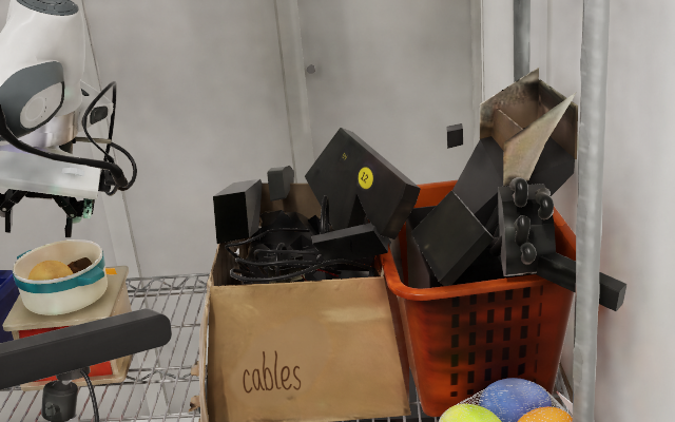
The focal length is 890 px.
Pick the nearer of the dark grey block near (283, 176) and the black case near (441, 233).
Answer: black case
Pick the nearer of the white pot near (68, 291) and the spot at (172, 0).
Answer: white pot near (68, 291)
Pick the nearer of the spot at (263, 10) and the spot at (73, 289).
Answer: spot at (73, 289)
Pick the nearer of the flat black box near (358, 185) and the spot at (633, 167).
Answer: spot at (633, 167)
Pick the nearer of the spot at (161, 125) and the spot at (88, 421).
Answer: spot at (88, 421)
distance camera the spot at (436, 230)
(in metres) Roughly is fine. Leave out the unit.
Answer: 1.1
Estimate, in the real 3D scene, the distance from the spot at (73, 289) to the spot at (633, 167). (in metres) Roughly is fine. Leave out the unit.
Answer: 0.8
